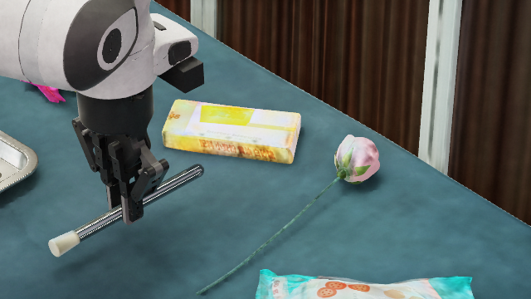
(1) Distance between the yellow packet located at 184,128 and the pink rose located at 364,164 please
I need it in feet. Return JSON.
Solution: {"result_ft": 0.7}
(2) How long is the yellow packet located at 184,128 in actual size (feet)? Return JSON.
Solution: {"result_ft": 0.5}
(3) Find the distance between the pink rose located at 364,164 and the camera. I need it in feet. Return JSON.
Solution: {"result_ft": 5.9}
